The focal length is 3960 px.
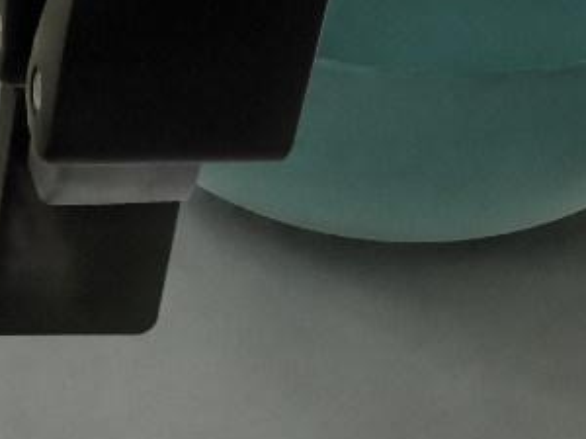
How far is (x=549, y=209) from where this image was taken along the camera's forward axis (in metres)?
0.731

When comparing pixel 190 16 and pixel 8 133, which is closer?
pixel 190 16

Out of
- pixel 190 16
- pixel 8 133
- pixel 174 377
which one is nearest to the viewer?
pixel 190 16

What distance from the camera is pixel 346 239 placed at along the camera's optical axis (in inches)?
29.40

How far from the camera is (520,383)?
0.723m

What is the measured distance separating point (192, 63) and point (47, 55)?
0.61 inches

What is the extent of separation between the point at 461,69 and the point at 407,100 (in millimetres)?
94

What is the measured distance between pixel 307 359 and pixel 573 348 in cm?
4.9

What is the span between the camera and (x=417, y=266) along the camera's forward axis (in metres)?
0.743

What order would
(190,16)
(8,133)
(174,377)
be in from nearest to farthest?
(190,16) < (8,133) < (174,377)

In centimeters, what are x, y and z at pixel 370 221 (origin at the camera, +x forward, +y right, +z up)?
(72.6, 1.4, 0.0)

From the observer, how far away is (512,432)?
2.344ft

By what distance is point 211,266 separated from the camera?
2.426 ft

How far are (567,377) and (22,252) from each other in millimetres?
284

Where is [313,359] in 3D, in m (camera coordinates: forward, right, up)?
(0.724, 0.004, -0.026)

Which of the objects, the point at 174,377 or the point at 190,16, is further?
the point at 174,377

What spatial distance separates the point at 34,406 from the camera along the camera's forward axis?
2.335ft

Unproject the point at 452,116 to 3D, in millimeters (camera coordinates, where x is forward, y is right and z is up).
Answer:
(689, 28, 18)

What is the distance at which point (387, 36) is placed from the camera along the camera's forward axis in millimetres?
784

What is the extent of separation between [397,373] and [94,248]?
0.271 meters

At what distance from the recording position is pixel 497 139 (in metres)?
0.695

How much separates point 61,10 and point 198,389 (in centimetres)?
31.8

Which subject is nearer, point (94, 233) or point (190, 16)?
point (190, 16)
